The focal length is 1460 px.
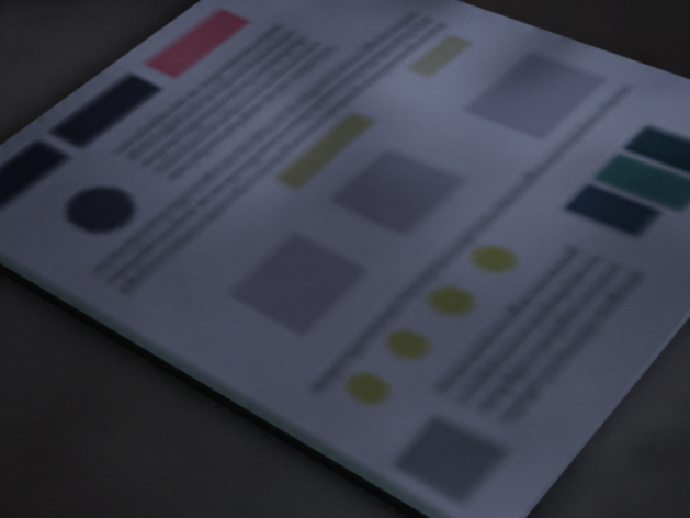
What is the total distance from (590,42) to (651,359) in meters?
0.11

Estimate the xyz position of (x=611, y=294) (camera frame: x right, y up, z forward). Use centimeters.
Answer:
(5.2, -0.7, 28.5)

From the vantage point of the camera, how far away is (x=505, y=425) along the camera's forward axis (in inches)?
10.23

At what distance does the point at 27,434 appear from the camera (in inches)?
10.24

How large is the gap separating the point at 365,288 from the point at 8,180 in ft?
0.26

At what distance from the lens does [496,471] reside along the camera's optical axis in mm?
252

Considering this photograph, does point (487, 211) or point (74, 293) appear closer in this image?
point (74, 293)

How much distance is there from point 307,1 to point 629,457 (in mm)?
151

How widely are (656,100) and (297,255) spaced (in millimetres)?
97

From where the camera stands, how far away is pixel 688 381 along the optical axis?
0.27 m

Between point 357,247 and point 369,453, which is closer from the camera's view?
point 369,453

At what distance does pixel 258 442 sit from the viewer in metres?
0.26

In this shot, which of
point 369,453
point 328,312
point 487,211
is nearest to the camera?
point 369,453

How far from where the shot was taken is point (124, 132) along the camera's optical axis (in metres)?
0.32

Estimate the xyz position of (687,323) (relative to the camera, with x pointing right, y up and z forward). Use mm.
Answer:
(67, -13, 285)

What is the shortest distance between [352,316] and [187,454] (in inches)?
1.70

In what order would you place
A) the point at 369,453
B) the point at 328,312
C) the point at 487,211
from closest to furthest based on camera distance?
the point at 369,453 < the point at 328,312 < the point at 487,211

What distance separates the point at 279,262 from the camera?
0.29 m

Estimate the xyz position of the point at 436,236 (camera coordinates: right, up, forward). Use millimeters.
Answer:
(18, 5, 296)

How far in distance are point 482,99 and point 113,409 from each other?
0.383 ft

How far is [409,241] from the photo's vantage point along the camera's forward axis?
0.29m

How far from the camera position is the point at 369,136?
1.047 ft

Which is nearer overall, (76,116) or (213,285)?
(213,285)
